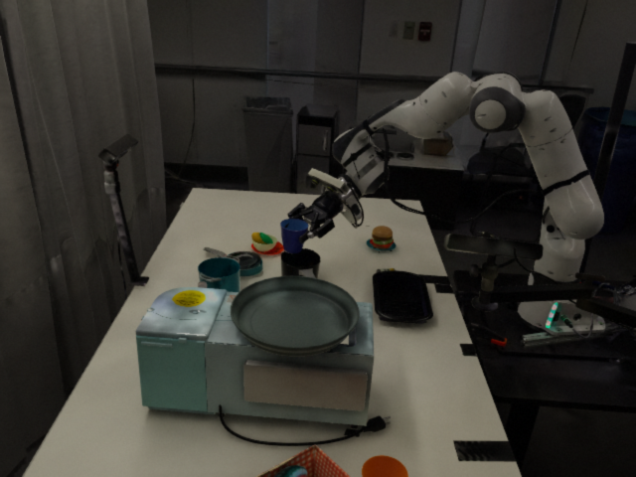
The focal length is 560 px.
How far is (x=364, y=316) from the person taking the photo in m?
1.149

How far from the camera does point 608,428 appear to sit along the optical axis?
7.268 ft

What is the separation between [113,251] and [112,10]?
3.442 feet

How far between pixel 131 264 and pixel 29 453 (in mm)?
920

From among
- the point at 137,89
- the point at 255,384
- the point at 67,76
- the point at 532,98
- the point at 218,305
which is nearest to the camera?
the point at 255,384

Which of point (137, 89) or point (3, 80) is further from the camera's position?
point (137, 89)

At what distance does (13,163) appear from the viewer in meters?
1.616

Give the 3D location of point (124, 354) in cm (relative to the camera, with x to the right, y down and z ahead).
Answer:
(-45.1, 27.0, 131.9)

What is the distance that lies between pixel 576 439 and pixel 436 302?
1.042 metres

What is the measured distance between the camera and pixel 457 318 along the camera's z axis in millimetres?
1526

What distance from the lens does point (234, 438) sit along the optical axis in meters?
1.106

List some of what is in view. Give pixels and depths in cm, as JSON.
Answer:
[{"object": "blue cup", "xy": [291, 245], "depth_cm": 156.2}, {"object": "grey pan", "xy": [276, 309], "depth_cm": 114.5}, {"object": "black baking tray", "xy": [391, 305], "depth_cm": 156.1}]

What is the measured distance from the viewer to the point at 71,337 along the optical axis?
2134 millimetres

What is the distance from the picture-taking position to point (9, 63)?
1661 mm

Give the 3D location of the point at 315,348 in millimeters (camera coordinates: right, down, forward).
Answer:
(-4, 193, 993)

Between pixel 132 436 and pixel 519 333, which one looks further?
pixel 519 333

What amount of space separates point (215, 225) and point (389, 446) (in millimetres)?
1097

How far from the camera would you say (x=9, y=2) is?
1599mm
